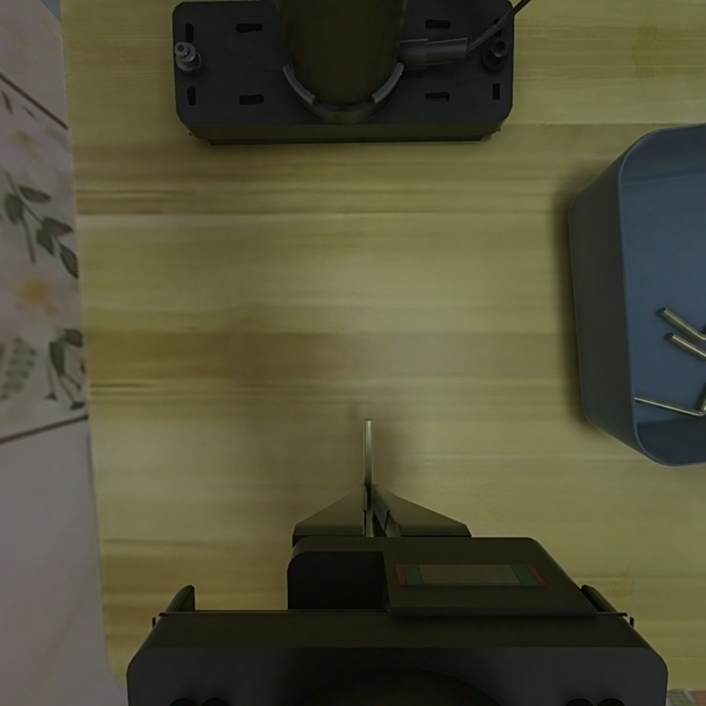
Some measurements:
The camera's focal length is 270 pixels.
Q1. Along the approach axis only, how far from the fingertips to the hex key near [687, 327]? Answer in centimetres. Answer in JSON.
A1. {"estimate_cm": 3.3}

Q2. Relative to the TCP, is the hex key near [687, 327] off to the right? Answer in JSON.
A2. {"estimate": true}

